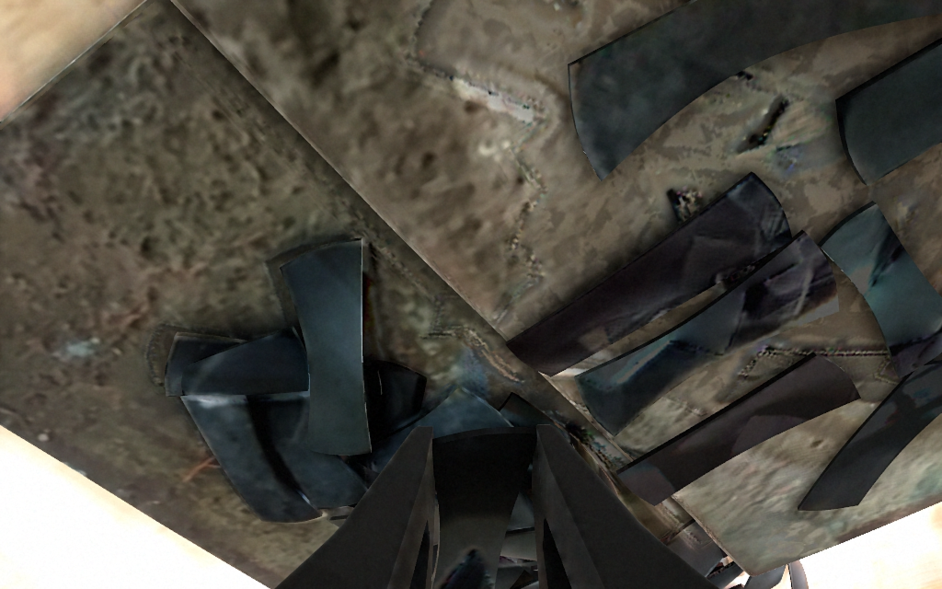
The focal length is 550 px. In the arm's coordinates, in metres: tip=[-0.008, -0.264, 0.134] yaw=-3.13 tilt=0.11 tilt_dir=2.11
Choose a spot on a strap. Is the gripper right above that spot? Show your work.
Strap: at (323, 276)
Where the gripper would land: (469, 302)
Error right in the image ≈ -0.033 m
Error up in the image ≈ 0.011 m
Image right, in the arm's axes = (cos(yaw), sin(yaw)) = (cos(-3.13), sin(-3.13)) = (-1.000, -0.012)
Image up, in the arm's axes = (-sin(yaw), cos(yaw)) = (0.012, -1.000)
Move = error right · image right + error up · image up = -0.033 · (-1.000, -0.012) + 0.011 · (0.012, -1.000) = (0.033, -0.011) m
Target = tip + move = (-0.008, -0.264) + (0.033, -0.011) = (0.025, -0.275) m
Length of the move = √(0.033² + (-0.011)²) = 0.035 m
Lined up (within 0.02 m)? 0.035 ≥ 0.02, so no
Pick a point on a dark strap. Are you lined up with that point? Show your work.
Dark strap: at (675, 356)
Where the gripper would land: (469, 302)
Error right in the image ≈ 0.045 m
Error up in the image ≈ -0.004 m
Image right, in the arm's axes = (cos(yaw), sin(yaw)) = (cos(-3.13), sin(-3.13)) = (-1.000, -0.012)
Image up, in the arm's axes = (-sin(yaw), cos(yaw)) = (0.012, -1.000)
Move = error right · image right + error up · image up = 0.045 · (-1.000, -0.012) + (-0.004) · (0.012, -1.000) = (-0.045, 0.003) m
Target = tip + move = (-0.008, -0.264) + (-0.045, 0.003) = (-0.053, -0.261) m
Length of the move = √((-0.045)² + 0.003²) = 0.045 m
Lined up (within 0.02 m)? 0.045 ≥ 0.02, so no
